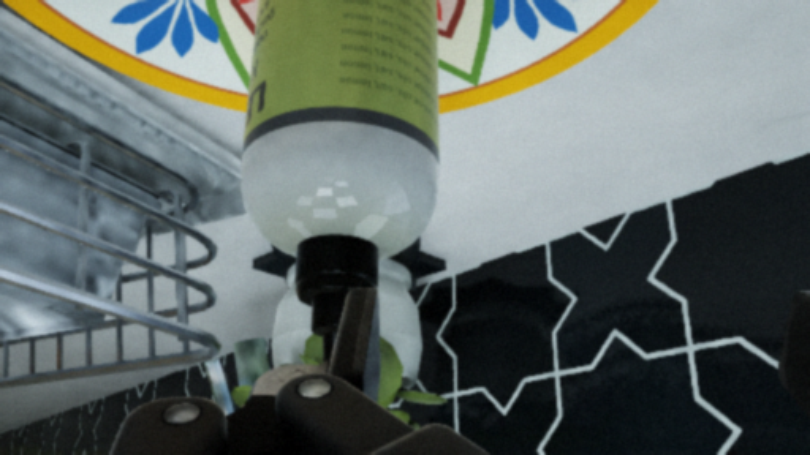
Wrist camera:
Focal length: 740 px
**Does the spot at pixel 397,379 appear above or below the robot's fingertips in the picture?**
Below.

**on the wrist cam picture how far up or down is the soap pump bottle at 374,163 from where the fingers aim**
Up: 0.7 inches.

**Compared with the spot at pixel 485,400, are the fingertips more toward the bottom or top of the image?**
Top.

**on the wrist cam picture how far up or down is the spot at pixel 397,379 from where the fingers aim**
Down: 7.5 inches.

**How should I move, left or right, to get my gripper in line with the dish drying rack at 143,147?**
Left.

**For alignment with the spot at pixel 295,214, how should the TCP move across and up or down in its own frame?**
Left: 2.9 inches, up: 0.1 inches.

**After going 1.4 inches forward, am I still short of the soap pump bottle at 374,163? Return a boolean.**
True

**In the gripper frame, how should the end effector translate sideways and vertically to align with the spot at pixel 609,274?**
Right: 4.1 inches, down: 5.4 inches.

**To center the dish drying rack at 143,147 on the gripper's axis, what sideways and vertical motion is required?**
Left: 7.9 inches, down: 1.1 inches.

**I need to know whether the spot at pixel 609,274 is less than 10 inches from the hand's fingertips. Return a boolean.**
False

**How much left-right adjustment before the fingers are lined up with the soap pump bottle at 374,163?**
Left: 1.9 inches.

